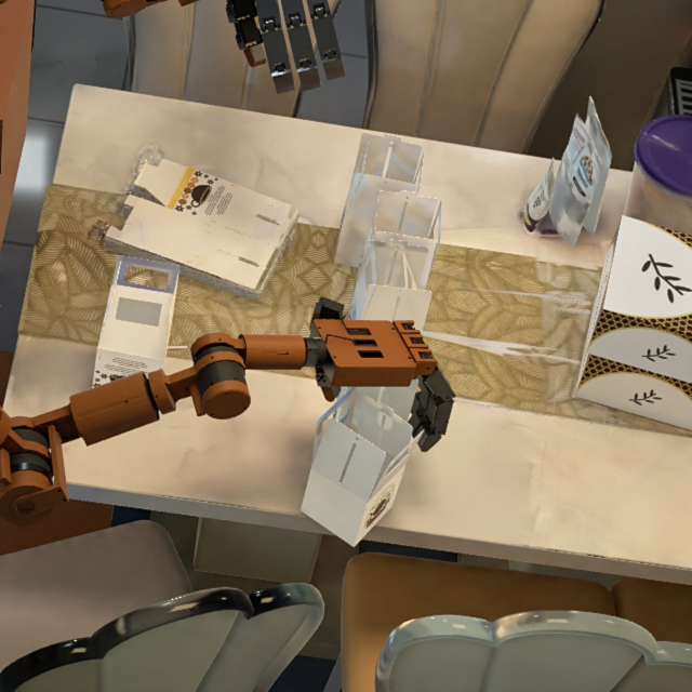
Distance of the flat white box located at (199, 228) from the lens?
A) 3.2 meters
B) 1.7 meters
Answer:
A)
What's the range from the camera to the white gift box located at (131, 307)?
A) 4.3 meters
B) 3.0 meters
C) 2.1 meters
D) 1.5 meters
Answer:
B)
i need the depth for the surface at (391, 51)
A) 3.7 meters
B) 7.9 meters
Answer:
A)
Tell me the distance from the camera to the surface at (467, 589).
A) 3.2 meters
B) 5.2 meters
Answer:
A)
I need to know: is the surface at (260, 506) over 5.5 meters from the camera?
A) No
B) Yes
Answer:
A)
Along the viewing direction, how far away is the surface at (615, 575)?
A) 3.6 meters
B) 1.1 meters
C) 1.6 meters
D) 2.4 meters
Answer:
A)
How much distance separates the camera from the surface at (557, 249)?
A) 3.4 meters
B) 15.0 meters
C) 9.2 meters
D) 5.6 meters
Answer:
A)
